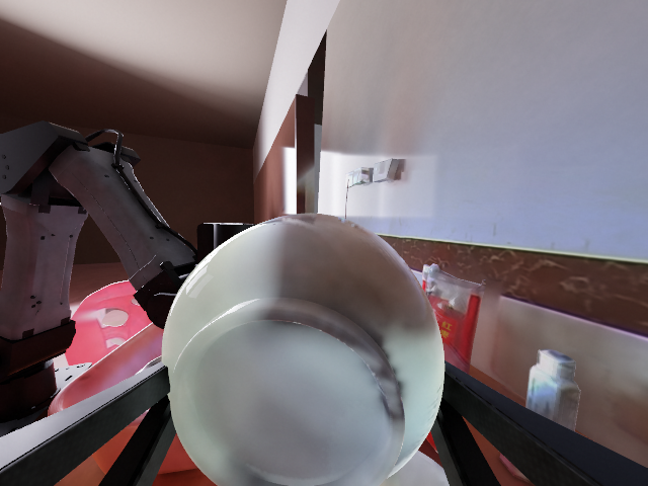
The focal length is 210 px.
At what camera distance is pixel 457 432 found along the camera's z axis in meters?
0.07

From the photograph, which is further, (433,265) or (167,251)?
(433,265)

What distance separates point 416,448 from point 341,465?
0.03m

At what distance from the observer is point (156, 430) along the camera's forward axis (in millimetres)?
69

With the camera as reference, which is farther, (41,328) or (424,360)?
(41,328)

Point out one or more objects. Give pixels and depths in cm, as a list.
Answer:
- white wall socket (356, 179): 84.4 cm

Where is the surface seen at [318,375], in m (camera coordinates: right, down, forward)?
(-0.002, 0.038, 0.061)

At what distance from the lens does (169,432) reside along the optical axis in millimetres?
71

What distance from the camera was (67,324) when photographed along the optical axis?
33.9 cm

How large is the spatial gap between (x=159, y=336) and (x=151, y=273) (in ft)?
0.84

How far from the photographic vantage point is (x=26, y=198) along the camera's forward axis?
258 millimetres

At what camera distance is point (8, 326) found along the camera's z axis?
28.7 centimetres

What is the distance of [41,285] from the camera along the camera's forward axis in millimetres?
296

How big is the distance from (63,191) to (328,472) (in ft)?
1.44

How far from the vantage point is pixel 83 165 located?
246mm

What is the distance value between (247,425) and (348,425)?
0.03m

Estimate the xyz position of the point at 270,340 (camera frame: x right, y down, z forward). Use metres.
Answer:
(-0.015, 0.028, 0.061)

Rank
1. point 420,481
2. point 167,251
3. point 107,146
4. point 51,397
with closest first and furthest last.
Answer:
1. point 420,481
2. point 167,251
3. point 107,146
4. point 51,397
